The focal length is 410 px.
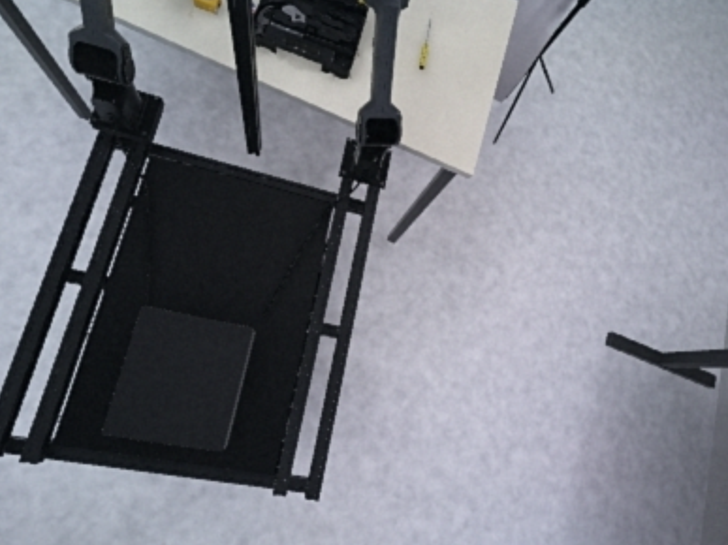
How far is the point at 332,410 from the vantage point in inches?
36.59

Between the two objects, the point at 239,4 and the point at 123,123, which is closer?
the point at 239,4

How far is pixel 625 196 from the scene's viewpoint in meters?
2.227

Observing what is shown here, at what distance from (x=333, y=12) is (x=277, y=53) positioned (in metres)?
0.202

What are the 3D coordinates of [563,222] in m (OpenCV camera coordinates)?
(1.034, -0.250, 2.103)

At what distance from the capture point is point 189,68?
6.193 feet

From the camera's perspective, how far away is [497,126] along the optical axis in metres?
2.159

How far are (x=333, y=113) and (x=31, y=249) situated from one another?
1295mm

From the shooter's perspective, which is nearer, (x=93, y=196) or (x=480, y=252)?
(x=93, y=196)

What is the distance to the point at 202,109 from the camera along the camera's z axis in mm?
1853

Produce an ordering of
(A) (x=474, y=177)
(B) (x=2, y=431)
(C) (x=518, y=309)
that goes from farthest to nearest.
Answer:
(A) (x=474, y=177), (C) (x=518, y=309), (B) (x=2, y=431)

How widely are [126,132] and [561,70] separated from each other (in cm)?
229.1

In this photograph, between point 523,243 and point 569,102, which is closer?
point 523,243

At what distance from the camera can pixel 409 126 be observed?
3.810ft

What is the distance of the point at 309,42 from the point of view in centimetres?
112.4

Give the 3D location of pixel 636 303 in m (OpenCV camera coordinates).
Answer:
(1.422, 0.167, 2.079)

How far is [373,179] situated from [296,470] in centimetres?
117.2

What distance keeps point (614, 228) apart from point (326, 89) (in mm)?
1782

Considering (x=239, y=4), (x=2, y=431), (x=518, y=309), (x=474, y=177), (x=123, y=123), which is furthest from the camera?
(x=474, y=177)

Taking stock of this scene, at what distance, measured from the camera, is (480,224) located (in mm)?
2001

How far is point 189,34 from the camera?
1.092 meters

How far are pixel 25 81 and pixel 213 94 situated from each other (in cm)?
70.3

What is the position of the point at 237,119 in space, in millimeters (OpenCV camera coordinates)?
(-549, -668, 1877)
